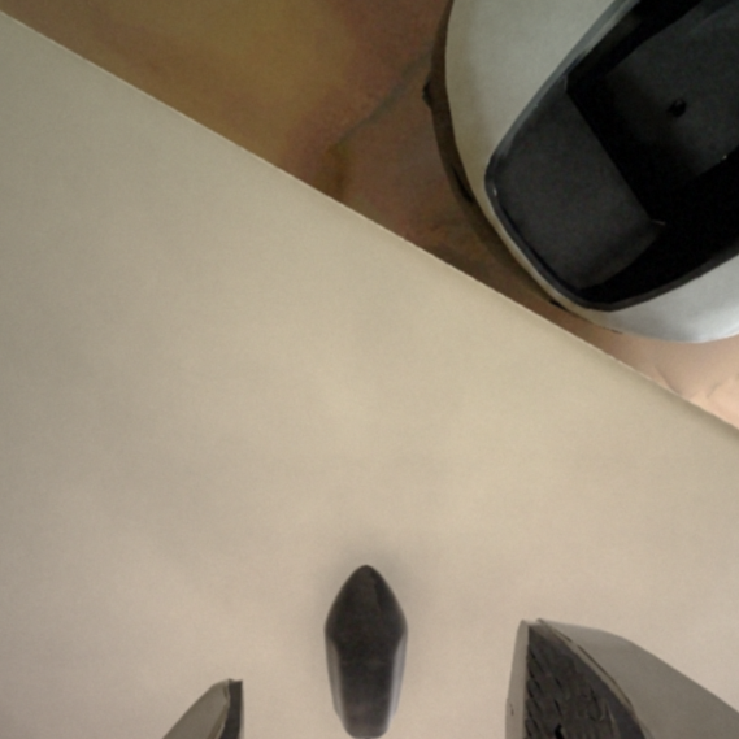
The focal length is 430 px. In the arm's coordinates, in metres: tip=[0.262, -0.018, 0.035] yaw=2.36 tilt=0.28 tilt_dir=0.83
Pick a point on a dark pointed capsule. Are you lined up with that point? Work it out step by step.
Dark pointed capsule: at (359, 681)
Going straight down, the gripper lands at: (373, 663)
Gap right in the picture ≈ -0.003 m
Gap up in the picture ≈ -0.006 m
Picture right, in the arm's axes = (cos(yaw), sin(yaw)) = (cos(2.36), sin(2.36)) = (-0.710, 0.704)
Picture up, in the arm's axes = (-sin(yaw), cos(yaw)) = (-0.704, -0.710)
Move = gap right * picture right + gap up * picture up = -0.003 * (-0.710, 0.704) + (-0.006) * (-0.704, -0.710) = (0.006, 0.002) m
New position = tip + move = (0.262, -0.018) + (0.006, 0.002) = (0.268, -0.016) m
Distance to move = sqrt(0.006^2 + 0.002^2) = 0.006 m
Lined up (within 0.02 m)? 0.006 < 0.02, so yes
